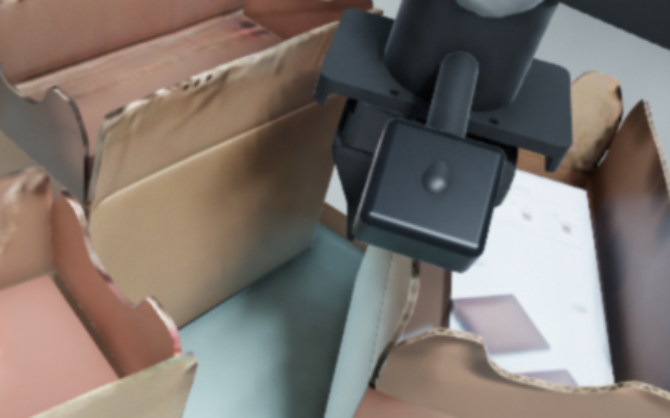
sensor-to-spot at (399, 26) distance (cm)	34.9
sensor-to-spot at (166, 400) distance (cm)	28.3
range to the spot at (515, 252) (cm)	42.9
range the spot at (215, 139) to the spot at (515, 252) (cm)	16.0
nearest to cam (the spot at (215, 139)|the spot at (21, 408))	spot at (21, 408)
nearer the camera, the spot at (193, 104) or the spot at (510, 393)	spot at (510, 393)
